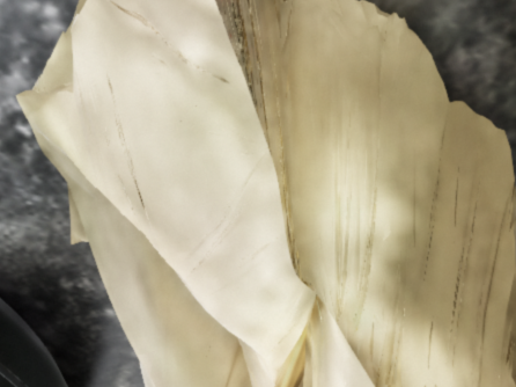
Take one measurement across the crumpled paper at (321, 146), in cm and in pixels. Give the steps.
Real size ~ 5.8 cm
Endpoints: (62, 176), (497, 127)
Apparent size = sqrt((497 - 62)**2 + (176 - 127)**2) = 438 px
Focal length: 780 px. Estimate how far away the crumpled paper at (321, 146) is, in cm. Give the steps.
Distance = focal length * real size / apparent size = 780 * 5.8 / 438 = 10.3 cm
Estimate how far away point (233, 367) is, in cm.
10.3
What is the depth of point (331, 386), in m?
0.10
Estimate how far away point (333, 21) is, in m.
0.11
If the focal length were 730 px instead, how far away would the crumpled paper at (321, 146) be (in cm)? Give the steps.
Distance = focal length * real size / apparent size = 730 * 5.8 / 438 = 9.7 cm
